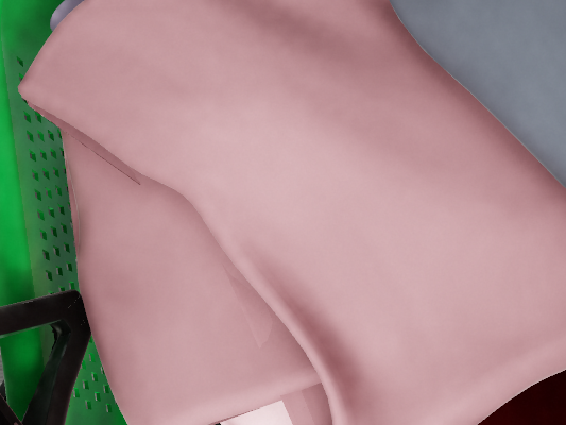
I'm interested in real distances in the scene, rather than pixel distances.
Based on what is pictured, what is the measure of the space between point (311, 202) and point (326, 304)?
3.3 centimetres

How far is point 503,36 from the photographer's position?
385mm

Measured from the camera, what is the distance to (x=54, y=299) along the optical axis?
41.4 centimetres

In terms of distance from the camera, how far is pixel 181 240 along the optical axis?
16.12 inches

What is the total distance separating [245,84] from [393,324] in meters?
0.090

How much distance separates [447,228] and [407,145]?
0.103 ft

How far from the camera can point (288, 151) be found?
0.393 m

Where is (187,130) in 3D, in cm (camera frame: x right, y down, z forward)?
(-3.1, -2.7, 39.8)

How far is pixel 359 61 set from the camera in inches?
16.26

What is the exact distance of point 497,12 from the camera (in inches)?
15.24

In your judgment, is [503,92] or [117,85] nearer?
[503,92]

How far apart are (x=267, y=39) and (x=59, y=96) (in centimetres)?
7.4

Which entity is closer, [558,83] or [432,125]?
[558,83]

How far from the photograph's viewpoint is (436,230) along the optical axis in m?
0.387

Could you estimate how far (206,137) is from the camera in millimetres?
396

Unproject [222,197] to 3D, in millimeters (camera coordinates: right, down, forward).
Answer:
(-20, -5, 397)

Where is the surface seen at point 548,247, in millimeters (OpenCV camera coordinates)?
(84, 11, 386)

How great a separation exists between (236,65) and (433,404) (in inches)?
4.94

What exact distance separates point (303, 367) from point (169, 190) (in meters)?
0.076

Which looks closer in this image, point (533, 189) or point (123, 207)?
point (533, 189)

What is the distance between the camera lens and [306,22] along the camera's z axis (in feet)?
1.380
